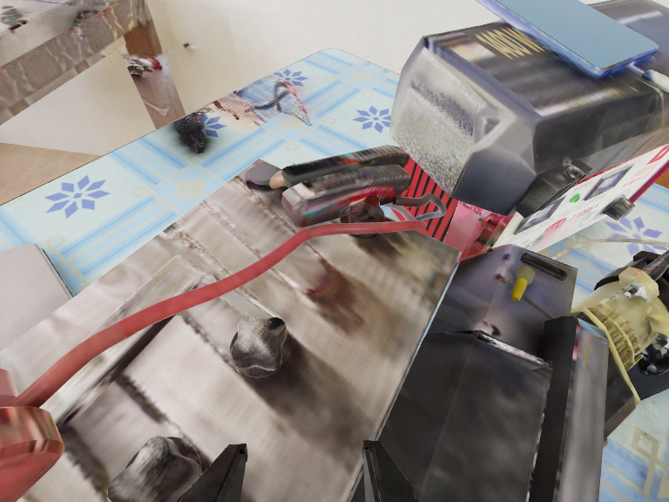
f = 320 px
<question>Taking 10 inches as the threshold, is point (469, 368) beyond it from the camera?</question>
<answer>no</answer>
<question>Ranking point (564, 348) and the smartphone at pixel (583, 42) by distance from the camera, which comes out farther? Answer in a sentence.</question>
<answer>Comparing point (564, 348) with the smartphone at pixel (583, 42), the object at greater depth is the smartphone at pixel (583, 42).</answer>
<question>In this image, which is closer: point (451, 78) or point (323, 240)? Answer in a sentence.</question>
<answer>Of point (323, 240) and point (451, 78), the one nearer the lens is point (323, 240).</answer>
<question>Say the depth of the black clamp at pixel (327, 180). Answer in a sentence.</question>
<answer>The distance from the camera to the black clamp at pixel (327, 180) is 5.9 inches.</answer>
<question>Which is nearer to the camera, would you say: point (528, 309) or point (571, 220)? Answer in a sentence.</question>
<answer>Between point (528, 309) and point (571, 220), the lens is nearest to point (528, 309).</answer>
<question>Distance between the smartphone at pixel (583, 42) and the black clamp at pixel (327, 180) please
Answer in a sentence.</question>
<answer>The distance of the smartphone at pixel (583, 42) from the black clamp at pixel (327, 180) is about 10.8 inches.</answer>
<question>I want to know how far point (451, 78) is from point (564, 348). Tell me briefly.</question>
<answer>The distance separating point (451, 78) and point (564, 348) is roughly 7.7 inches.</answer>
